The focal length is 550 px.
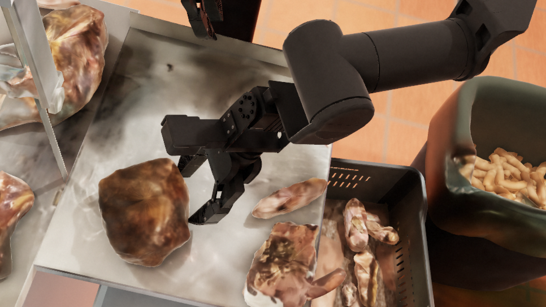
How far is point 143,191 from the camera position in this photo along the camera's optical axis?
2.649 ft

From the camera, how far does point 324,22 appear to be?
24.76 inches

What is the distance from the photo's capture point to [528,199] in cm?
160.3

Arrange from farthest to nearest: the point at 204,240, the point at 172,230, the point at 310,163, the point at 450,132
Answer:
the point at 450,132 → the point at 310,163 → the point at 204,240 → the point at 172,230

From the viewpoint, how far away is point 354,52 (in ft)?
2.030

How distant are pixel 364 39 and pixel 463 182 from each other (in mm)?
804

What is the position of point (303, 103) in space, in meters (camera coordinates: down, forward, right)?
(-0.057, 0.625, 0.034)

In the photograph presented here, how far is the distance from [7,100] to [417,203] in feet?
3.027

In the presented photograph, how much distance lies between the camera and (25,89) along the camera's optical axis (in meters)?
0.599

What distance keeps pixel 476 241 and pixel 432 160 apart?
262 millimetres

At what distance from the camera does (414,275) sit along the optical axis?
1309 mm

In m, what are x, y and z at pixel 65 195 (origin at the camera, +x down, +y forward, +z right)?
(0.065, 0.852, -0.321)

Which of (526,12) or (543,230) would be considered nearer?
(526,12)

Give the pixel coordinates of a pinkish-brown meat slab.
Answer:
[277, 269]

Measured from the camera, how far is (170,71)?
993mm

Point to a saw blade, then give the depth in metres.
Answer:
[48, 128], 0.730 metres

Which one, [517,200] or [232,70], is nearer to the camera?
[232,70]

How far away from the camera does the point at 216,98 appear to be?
0.983 m

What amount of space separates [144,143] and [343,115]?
0.436m
